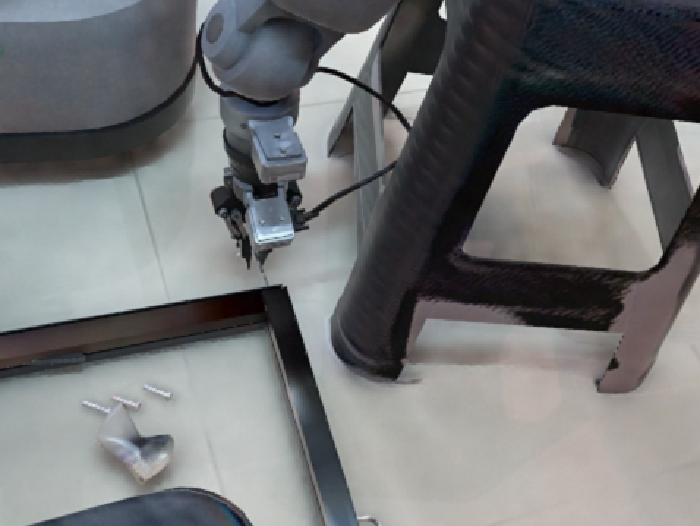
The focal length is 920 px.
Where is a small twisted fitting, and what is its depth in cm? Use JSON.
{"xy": [153, 449], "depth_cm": 86.5}
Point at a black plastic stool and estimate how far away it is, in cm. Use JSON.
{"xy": [595, 3], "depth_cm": 66.4}
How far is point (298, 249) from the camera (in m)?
1.094
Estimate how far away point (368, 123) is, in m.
1.004
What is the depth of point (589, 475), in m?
0.989
